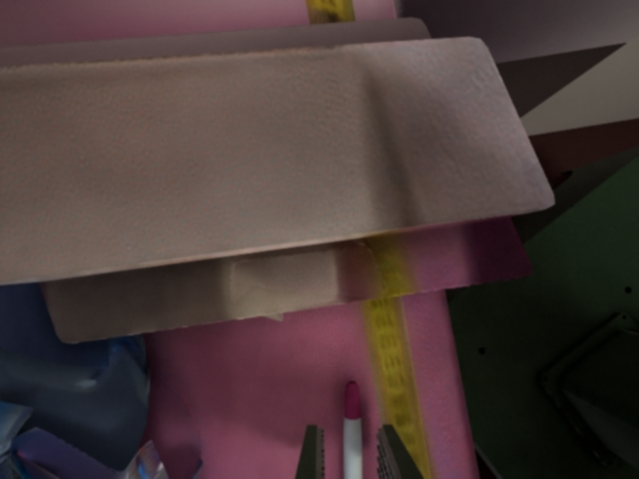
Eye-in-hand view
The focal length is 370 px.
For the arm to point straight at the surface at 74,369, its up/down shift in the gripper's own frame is 1.4 inches up.
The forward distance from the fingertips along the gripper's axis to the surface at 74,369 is 0.3 inches.
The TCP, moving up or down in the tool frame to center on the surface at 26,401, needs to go 0.8 inches up.
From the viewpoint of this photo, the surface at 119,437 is 7.3 inches away.
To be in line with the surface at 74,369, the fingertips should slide 5.2 inches left.
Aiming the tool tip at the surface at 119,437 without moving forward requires 4.5 inches left and 0.0 inches up.
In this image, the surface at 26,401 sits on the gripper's left.
